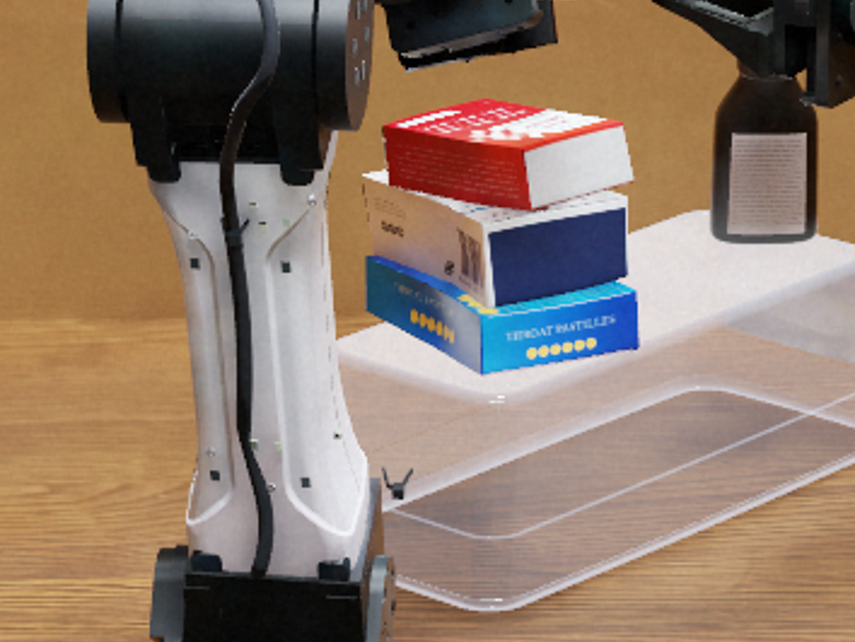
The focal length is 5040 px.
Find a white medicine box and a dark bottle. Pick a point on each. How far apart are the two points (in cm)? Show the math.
White medicine box: at (505, 237), depth ≈ 225.5 cm
Dark bottle: at (745, 160), depth ≈ 243.4 cm
Gap in the image plane ≈ 12.6 cm
Depth gap = 243.4 - 225.5 = 17.9 cm
Total distance = √(gap in the image plane² + depth gap²) = √(12.6² + 17.9²) = 21.9 cm
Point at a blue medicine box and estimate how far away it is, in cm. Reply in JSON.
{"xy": [414, 295], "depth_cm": 231.4}
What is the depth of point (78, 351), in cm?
260.5
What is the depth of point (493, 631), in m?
2.25
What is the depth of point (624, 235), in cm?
228.9
